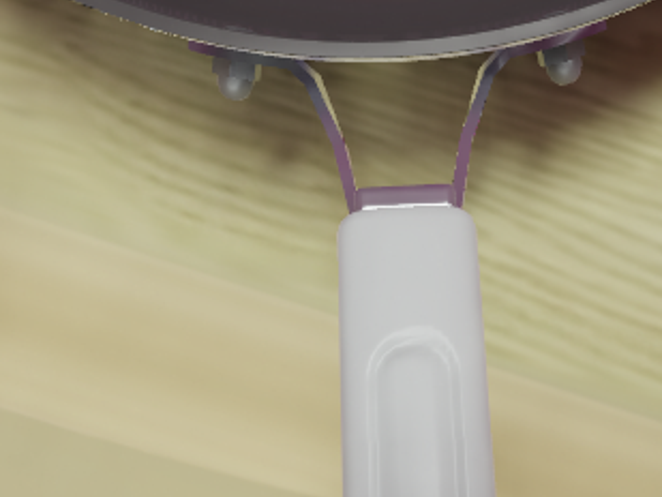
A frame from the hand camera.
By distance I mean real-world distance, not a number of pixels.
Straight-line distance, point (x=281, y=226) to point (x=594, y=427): 118 millimeters.
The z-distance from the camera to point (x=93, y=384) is 293 millimeters.
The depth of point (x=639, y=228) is 283 millimeters.
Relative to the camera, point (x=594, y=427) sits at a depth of 273 millimeters.
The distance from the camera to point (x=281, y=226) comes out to 295 millimeters.
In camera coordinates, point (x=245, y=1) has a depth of 273 millimeters.
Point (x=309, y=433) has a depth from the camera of 283 millimeters.
